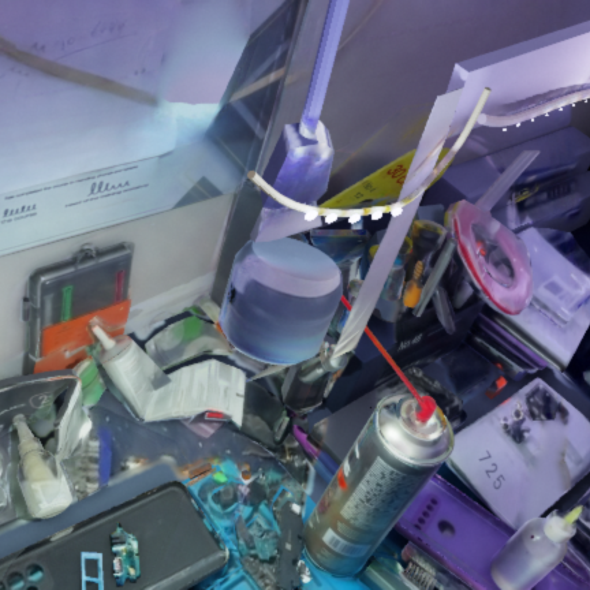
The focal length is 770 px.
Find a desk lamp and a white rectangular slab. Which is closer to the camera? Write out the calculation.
Desk lamp: at (267, 318), depth ≈ 36.3 cm
White rectangular slab: at (530, 455), depth ≈ 72.1 cm
Comparison: 36.3 < 72.1
Closer: desk lamp
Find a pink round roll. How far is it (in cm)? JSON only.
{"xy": [482, 261], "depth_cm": 70.0}
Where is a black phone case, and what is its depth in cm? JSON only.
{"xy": [182, 536], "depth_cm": 59.0}
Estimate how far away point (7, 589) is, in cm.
52.9
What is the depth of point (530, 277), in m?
0.743
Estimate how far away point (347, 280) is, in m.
0.751
